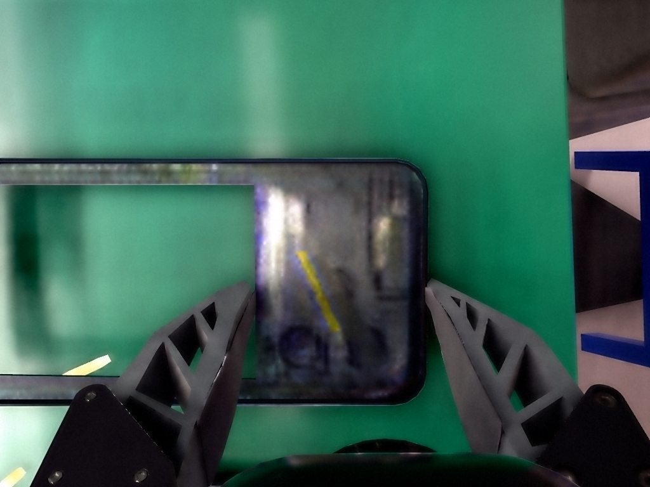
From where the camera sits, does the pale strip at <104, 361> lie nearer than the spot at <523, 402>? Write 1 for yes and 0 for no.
0
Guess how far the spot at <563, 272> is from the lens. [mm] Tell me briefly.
The spot at <563, 272> has a depth from the camera of 204 mm.
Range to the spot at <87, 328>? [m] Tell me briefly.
In this image, the depth of the spot at <87, 328> is roughly 0.206 m.
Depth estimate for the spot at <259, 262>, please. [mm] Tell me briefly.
The depth of the spot at <259, 262> is 176 mm.
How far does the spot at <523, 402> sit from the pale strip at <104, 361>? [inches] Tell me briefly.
The distance of the pale strip at <104, 361> from the spot at <523, 402> is about 5.8 in.
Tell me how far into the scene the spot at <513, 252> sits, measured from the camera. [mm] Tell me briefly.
From the viewpoint of this photo, the spot at <513, 252> is 204 mm away.
